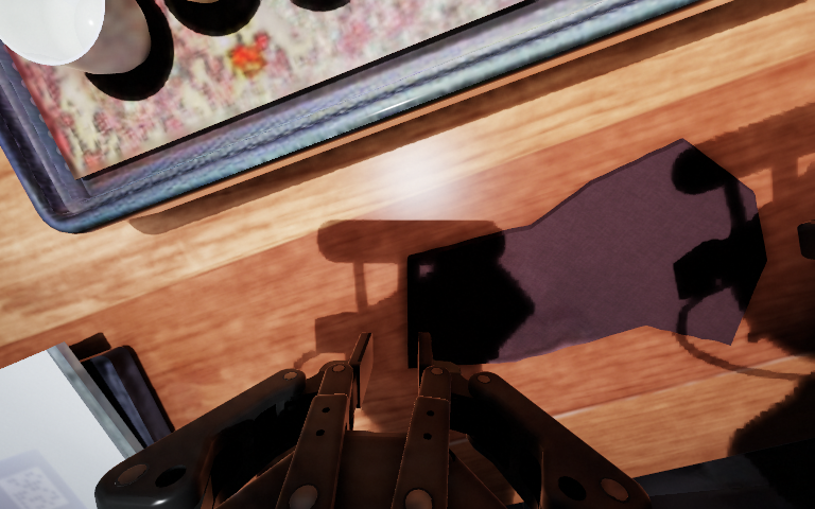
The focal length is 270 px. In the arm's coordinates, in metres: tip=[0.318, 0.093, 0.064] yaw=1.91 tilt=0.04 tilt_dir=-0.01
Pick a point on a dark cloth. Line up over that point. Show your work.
Dark cloth: pixel (493, 296)
Spot straight below the gripper: (401, 311)
Gap right in the image ≈ 0.070 m
Gap up in the image ≈ 0.017 m
Image right, in the arm's axes = (cos(yaw), sin(yaw)) = (cos(1.91), sin(1.91)) = (-0.333, 0.943)
Image up, in the arm's axes = (-sin(yaw), cos(yaw)) = (-0.943, -0.333)
Move = gap right * image right + gap up * image up = 0.070 * (-0.333, 0.943) + 0.017 * (-0.943, -0.333) = (-0.039, 0.060) m
New position = tip + move = (0.318, 0.093) + (-0.039, 0.060) = (0.279, 0.153) m
Distance to move = sqrt((-0.039)^2 + 0.060^2) = 0.072 m
Lined up already (within 0.02 m)? 0.072 >= 0.02, so no
